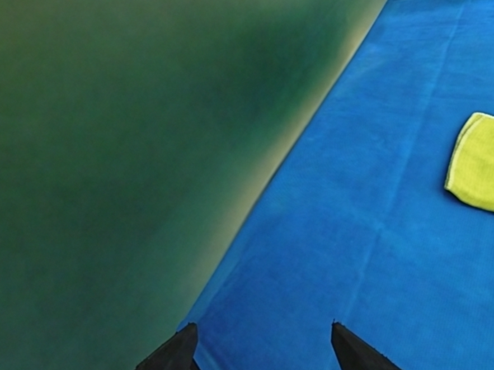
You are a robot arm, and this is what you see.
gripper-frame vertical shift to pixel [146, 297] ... Down by 11 centimeters.
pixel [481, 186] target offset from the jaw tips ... Right by 27 centimeters / up by 3 centimeters / forward by 15 centimeters.
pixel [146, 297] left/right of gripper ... Left.
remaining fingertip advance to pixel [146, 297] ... 13 centimeters.
